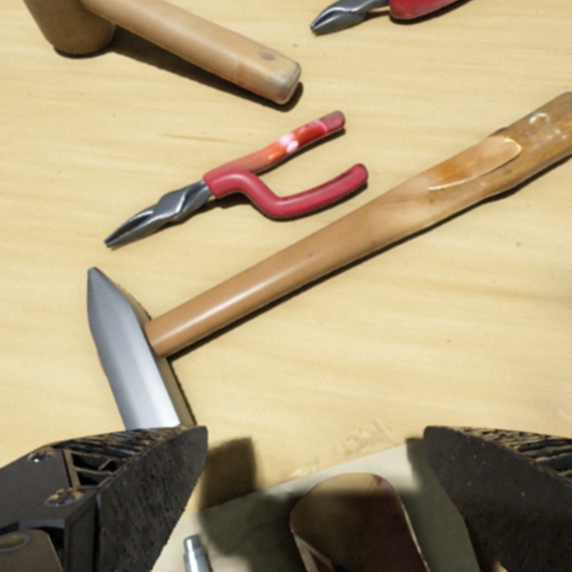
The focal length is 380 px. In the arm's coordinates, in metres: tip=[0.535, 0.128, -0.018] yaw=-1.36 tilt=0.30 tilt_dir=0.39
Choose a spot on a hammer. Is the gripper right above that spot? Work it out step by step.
Hammer: at (142, 400)
Spot straight below the gripper: (314, 433)
Offset right in the picture ≈ -0.079 m
Offset up in the picture ≈ 0.015 m
Picture right, in the arm's axes = (cos(yaw), sin(yaw)) = (cos(-1.36), sin(-1.36)) = (0.209, -0.978)
Picture up, in the arm's axes = (-sin(yaw), cos(yaw)) = (0.978, 0.209)
Move = offset right × picture right + offset up × picture up = -0.079 × (0.209, -0.978) + 0.015 × (0.978, 0.209) = (-0.002, 0.080) m
Target = tip + move = (0.535, 0.128) + (-0.002, 0.080) = (0.533, 0.208) m
Distance to move = √((-0.002)² + 0.080²) = 0.080 m
Lined up (within 0.02 m)? 0.080 ≥ 0.02, so no
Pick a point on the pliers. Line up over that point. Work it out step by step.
Pliers: at (218, 182)
Spot straight below the gripper: (314, 433)
Offset right in the picture ≈ -0.052 m
Offset up in the picture ≈ 0.137 m
Picture right, in the arm's axes = (cos(yaw), sin(yaw)) = (cos(-1.36), sin(-1.36)) = (0.209, -0.978)
Picture up, in the arm's axes = (-sin(yaw), cos(yaw)) = (0.978, 0.209)
Move = offset right × picture right + offset up × picture up = -0.052 × (0.209, -0.978) + 0.137 × (0.978, 0.209) = (0.123, 0.079) m
Target = tip + move = (0.535, 0.128) + (0.123, 0.079) = (0.658, 0.207) m
Distance to move = √(0.123² + 0.079²) = 0.146 m
Lined up before the move (within 0.02 m)? 0.146 ≥ 0.02, so no
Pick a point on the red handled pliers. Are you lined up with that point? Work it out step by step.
Red handled pliers: at (421, 0)
Spot straight below the gripper: (314, 433)
Offset right in the picture ≈ 0.085 m
Offset up in the picture ≈ 0.293 m
Picture right, in the arm's axes = (cos(yaw), sin(yaw)) = (cos(-1.36), sin(-1.36)) = (0.209, -0.978)
Picture up, in the arm's axes = (-sin(yaw), cos(yaw)) = (0.978, 0.209)
Move = offset right × picture right + offset up × picture up = 0.085 × (0.209, -0.978) + 0.293 × (0.978, 0.209) = (0.304, -0.022) m
Target = tip + move = (0.535, 0.128) + (0.304, -0.022) = (0.839, 0.106) m
Distance to move = √(0.304² + (-0.022)²) = 0.305 m
Lined up (within 0.02 m)? 0.305 ≥ 0.02, so no
